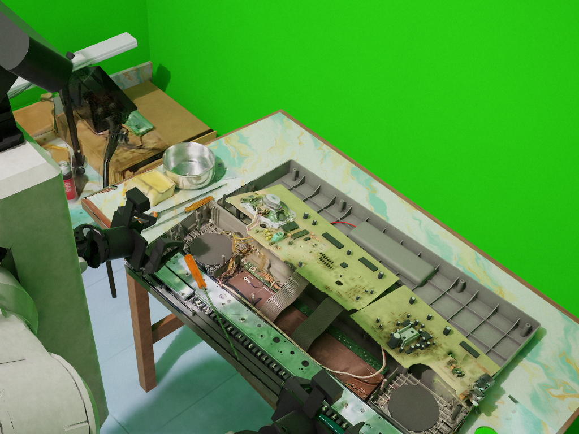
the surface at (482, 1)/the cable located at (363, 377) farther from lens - the surface at (482, 1)
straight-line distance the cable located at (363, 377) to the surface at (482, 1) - 0.86 metres
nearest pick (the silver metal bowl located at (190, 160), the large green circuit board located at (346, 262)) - the large green circuit board
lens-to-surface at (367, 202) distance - 1.57 metres
